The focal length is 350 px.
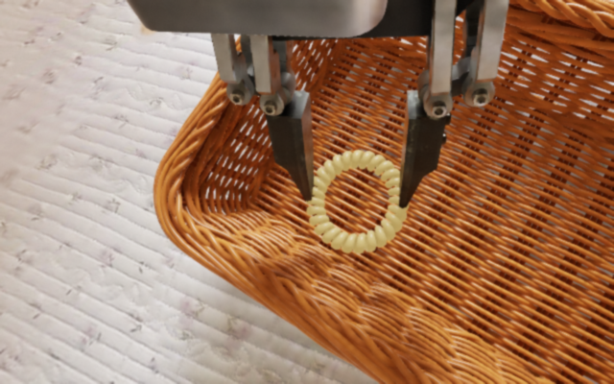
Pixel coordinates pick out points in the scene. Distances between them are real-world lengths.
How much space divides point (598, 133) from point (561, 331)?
113 mm

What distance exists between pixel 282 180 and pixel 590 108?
0.595 ft

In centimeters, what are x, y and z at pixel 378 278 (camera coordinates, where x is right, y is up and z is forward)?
(4.4, -5.3, 21.7)

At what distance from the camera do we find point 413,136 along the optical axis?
137mm

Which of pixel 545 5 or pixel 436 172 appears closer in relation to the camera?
pixel 545 5

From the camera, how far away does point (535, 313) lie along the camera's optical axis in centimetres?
18.8

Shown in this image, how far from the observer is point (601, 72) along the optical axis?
18.1 centimetres

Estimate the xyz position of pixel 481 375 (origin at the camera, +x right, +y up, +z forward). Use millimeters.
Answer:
(82, -86, 165)

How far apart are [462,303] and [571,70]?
0.454ft

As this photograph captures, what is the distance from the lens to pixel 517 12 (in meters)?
0.182

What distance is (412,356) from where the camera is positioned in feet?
0.515

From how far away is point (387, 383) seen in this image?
0.147 meters

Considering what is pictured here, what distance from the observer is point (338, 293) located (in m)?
0.181

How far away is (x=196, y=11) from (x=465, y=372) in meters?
0.185

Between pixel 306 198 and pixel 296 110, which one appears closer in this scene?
pixel 296 110

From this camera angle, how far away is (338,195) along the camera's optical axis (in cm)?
22.3

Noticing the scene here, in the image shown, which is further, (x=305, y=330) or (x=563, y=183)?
(x=563, y=183)
